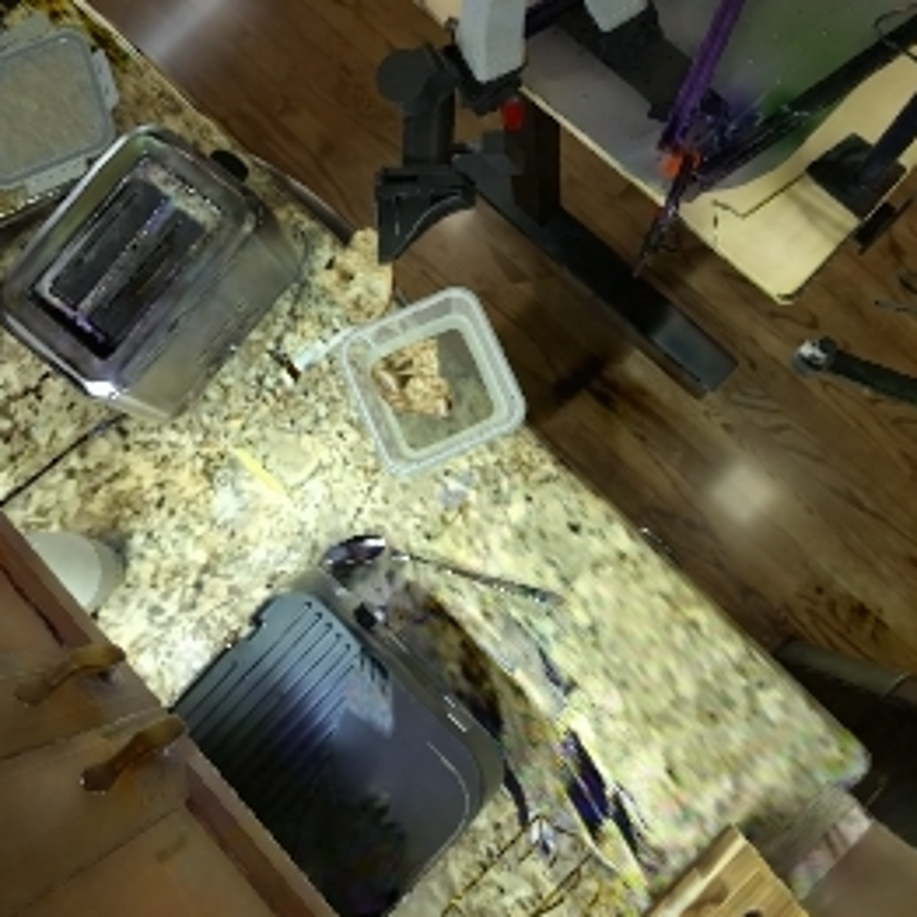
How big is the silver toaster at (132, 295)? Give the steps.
Real span ≈ 29.3 cm
Endpoints: (63, 380), (244, 161)
Span in pixels = √((244 − 63)² + (380 − 161)²) = 284 px
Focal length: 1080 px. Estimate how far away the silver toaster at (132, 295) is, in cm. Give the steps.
Depth = focal length × real span ÷ span in pixels = 1080 × 29.3 ÷ 284 = 111.4 cm
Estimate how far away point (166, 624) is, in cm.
117.8
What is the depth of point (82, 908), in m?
0.443
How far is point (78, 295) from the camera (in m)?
1.160
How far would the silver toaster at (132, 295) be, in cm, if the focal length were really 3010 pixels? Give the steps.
Depth = focal length × real span ÷ span in pixels = 3010 × 29.3 ÷ 284 = 310.5 cm
